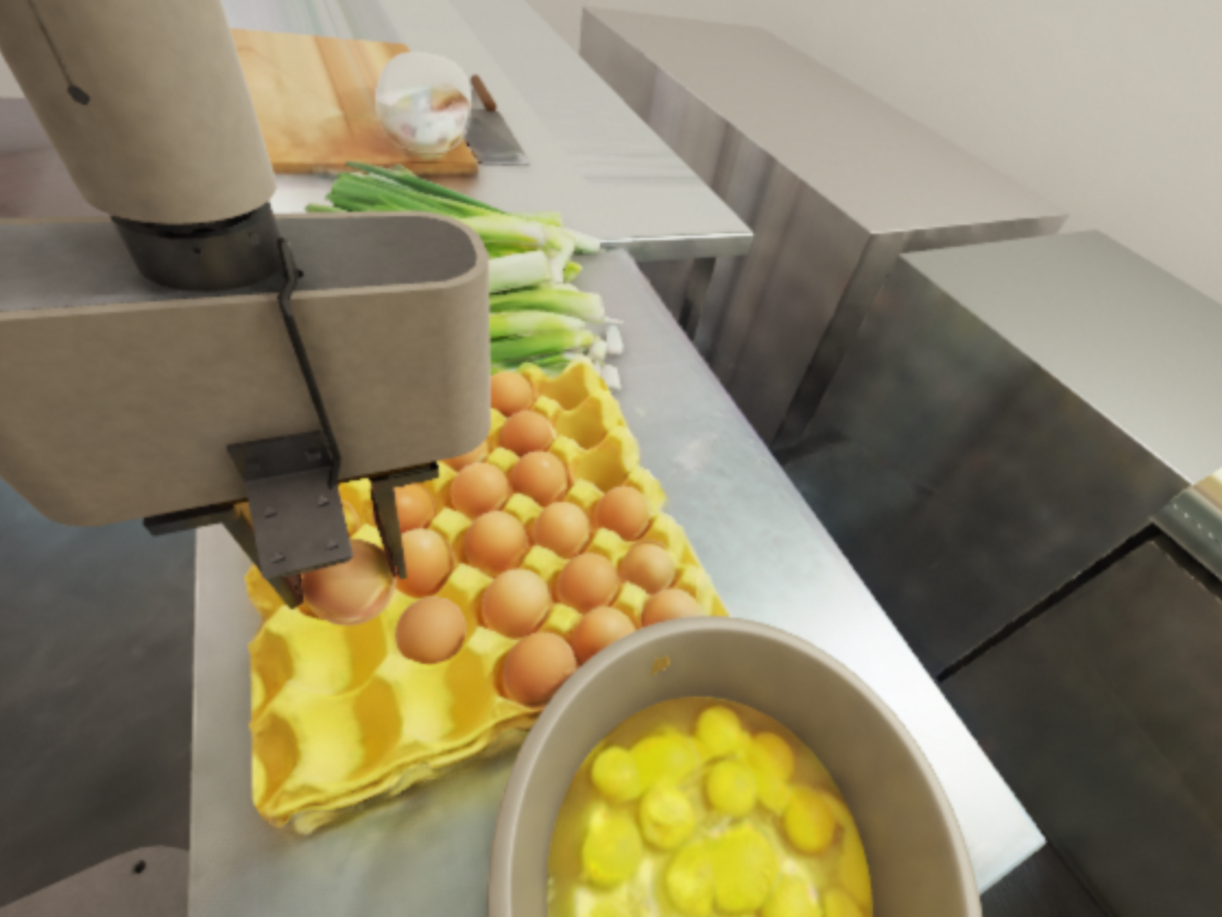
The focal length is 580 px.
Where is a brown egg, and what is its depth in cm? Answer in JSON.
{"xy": [570, 540], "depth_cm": 41.7}
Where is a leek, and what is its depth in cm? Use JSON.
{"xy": [559, 337], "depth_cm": 57.9}
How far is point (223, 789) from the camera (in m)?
0.334
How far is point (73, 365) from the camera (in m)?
0.151
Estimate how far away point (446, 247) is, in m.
0.194
